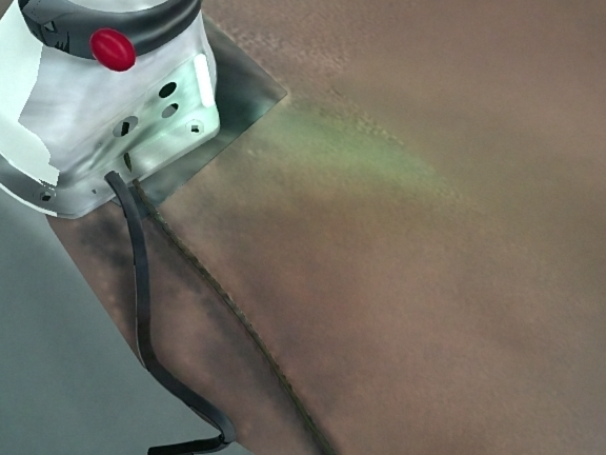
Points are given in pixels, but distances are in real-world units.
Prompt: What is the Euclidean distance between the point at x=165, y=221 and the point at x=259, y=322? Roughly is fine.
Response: around 5 in

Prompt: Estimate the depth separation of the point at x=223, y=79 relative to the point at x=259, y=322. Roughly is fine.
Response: around 3 in

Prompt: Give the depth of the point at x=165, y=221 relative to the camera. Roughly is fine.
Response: around 19 in

